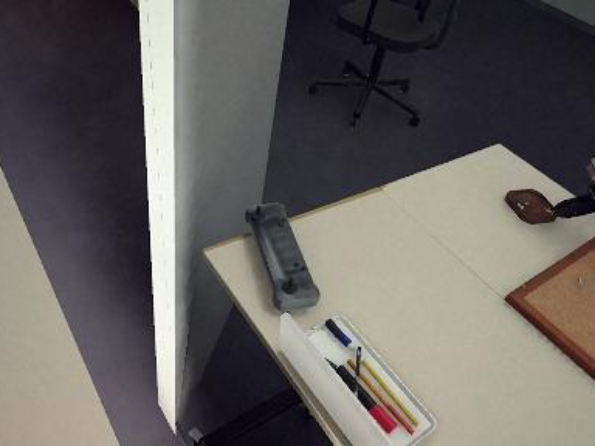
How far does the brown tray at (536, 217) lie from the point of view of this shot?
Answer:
101.3 centimetres.
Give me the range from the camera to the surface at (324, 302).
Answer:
78.1 centimetres.
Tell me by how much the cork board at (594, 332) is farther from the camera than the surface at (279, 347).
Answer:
10.9 centimetres.
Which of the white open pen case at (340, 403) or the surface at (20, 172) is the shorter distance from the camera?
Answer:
The white open pen case at (340, 403).
